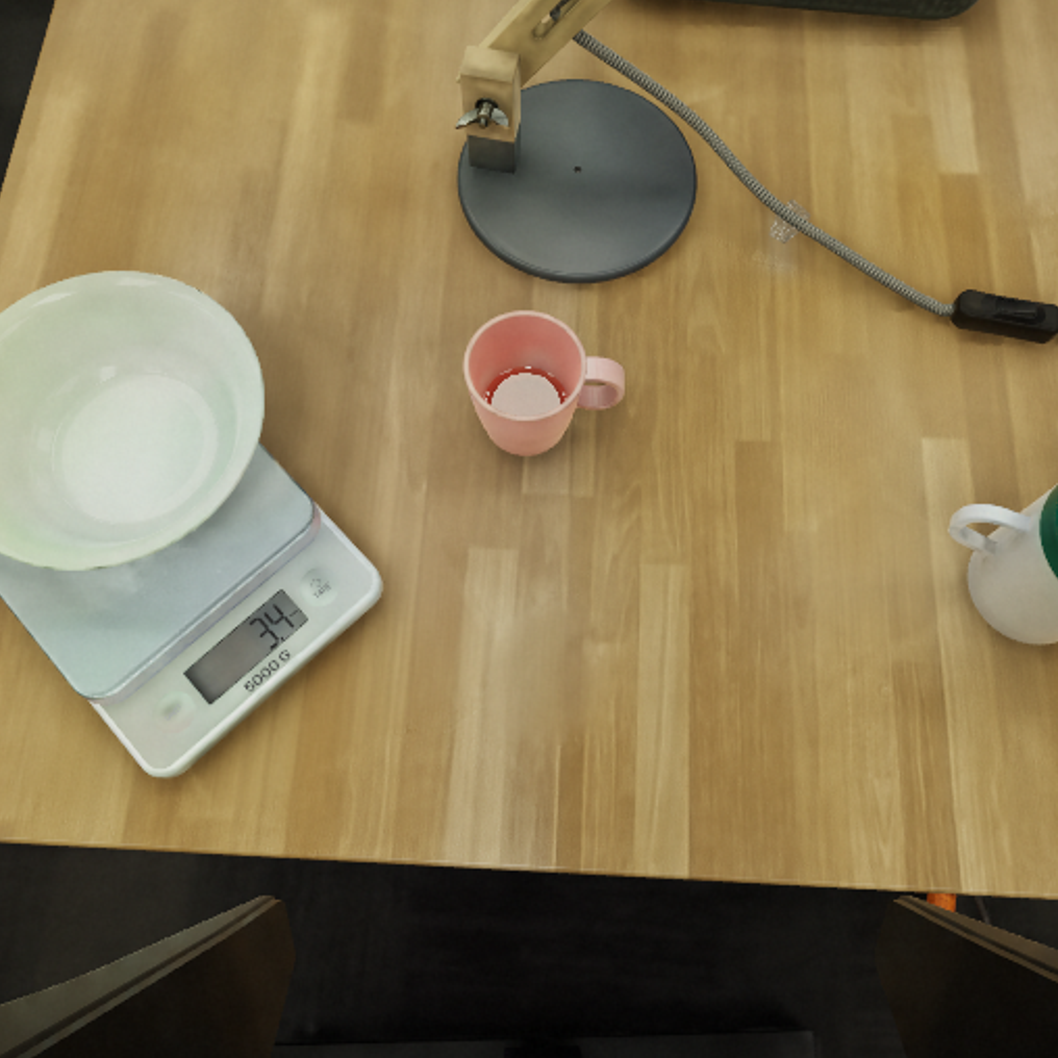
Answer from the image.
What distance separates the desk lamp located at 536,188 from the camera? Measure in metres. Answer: Estimated at 0.565 metres.
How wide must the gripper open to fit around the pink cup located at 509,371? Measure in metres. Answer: I'd say 0.064 metres.
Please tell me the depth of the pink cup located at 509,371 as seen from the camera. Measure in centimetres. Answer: I'd say 51.8 centimetres.
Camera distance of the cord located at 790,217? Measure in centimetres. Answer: Its depth is about 54.2 centimetres.
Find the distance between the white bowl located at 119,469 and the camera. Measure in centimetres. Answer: Its depth is about 48.0 centimetres.
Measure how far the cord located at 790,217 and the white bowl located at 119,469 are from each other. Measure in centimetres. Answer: Looks like 40.3 centimetres.
